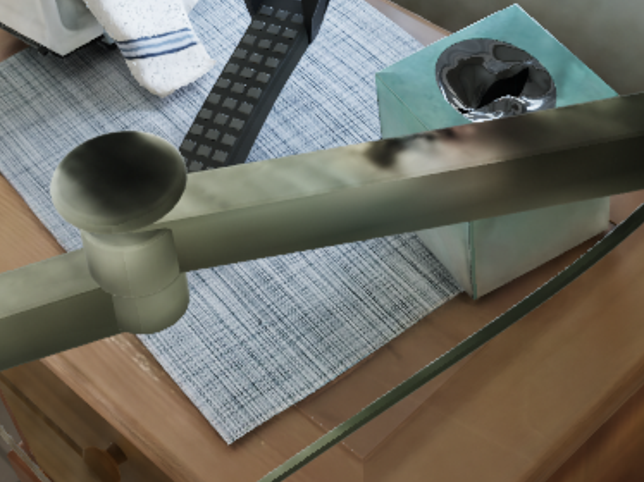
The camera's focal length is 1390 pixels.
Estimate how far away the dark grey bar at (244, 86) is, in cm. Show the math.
Actual size ≈ 4.7 cm
Endpoints: (220, 73), (274, 103)
Size in the image = √((274 - 220)² + (103 - 73)²) = 62 px
Distance from the camera = focal length · actual size / size in the image = 1390 · 4.7 / 62 = 105.4 cm
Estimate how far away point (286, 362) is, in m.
0.94
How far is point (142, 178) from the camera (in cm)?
40.0
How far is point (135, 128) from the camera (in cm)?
111.3
